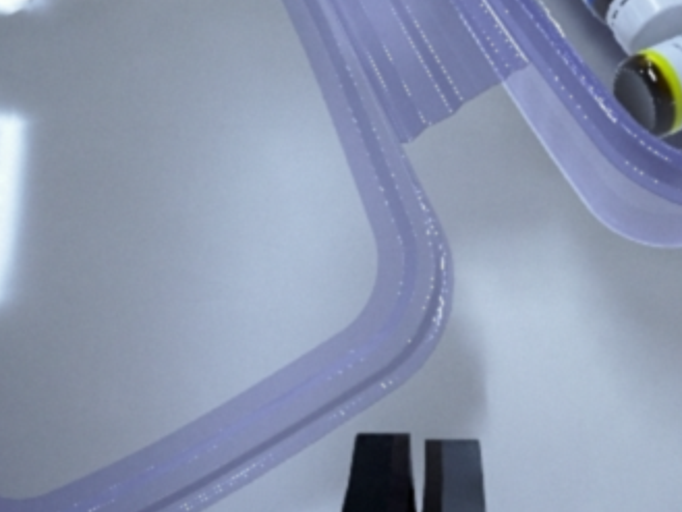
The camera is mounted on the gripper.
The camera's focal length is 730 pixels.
> i need the depth for the spot at 521,428
(A) 55 cm (B) 9 cm (C) 17 cm (D) 31 cm
C
> How far does the spot at 469,508 lie from the point of view of this shot?
(A) 8 cm (B) 5 cm (C) 3 cm
A
> Need to know the nearer one: the spot at 641,450 or the spot at 490,150.
(A) the spot at 641,450 (B) the spot at 490,150
A
> Depth estimate for the spot at 521,266, please.
(A) 19 cm (B) 40 cm
A
> From the spot at 492,510, how far is the spot at 521,266?
(A) 6 cm (B) 3 cm
A
> Say the depth of the spot at 492,510.
(A) 8 cm (B) 4 cm (C) 2 cm (D) 16 cm
D
> Report the depth value at the spot at 463,399.
(A) 18 cm (B) 12 cm
A
